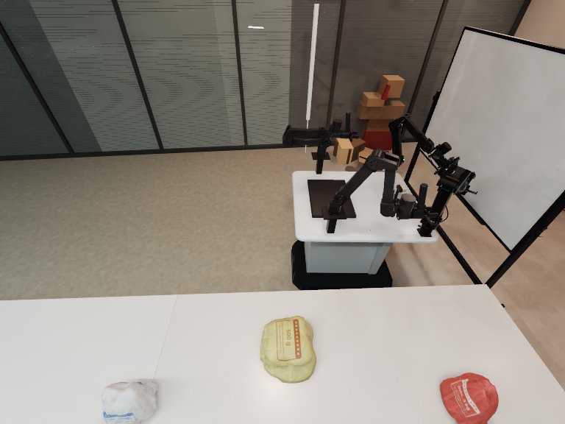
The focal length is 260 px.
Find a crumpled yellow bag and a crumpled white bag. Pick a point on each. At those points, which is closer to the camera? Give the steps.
Crumpled yellow bag: pixel (293, 335), depth ≈ 91.9 cm
Crumpled white bag: pixel (117, 403), depth ≈ 73.5 cm
Comparison: 73.5 < 91.9
Closer: crumpled white bag
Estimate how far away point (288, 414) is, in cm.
82.4
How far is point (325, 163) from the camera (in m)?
3.420
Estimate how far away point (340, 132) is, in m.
1.688
